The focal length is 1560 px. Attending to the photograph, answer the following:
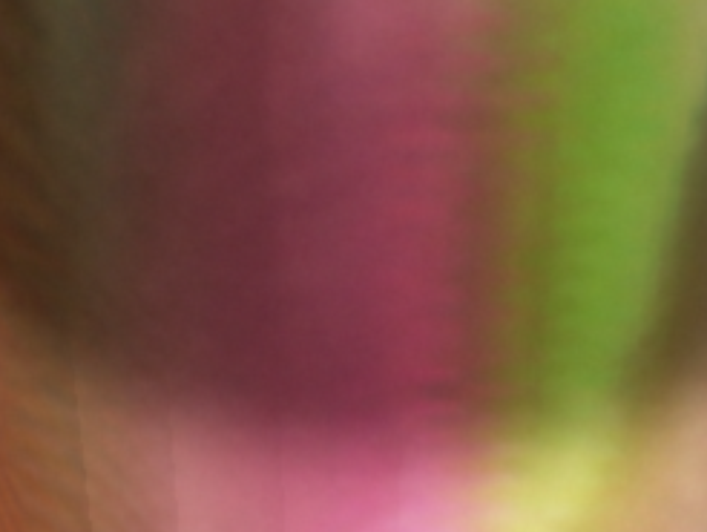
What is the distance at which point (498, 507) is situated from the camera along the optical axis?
0.178 ft

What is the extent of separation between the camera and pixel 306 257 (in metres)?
0.050

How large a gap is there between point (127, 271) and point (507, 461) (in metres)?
0.014

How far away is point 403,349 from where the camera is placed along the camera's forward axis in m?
0.051

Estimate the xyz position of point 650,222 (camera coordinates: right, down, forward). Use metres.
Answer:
(0.010, -0.001, 0.050)

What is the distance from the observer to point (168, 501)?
5.7cm

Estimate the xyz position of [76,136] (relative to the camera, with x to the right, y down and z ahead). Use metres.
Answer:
(-0.009, -0.004, 0.051)

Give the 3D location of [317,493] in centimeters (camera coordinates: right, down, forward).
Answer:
(-0.1, 0.8, 5.4)

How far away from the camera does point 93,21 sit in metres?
0.049

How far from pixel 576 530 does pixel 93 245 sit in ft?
0.064

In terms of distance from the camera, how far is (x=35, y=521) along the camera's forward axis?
6.2cm

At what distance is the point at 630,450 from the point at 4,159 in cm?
2.4

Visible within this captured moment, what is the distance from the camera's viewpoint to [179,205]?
0.166 feet

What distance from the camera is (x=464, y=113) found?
47 mm

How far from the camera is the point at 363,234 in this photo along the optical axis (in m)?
0.049

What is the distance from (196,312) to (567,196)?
0.042ft
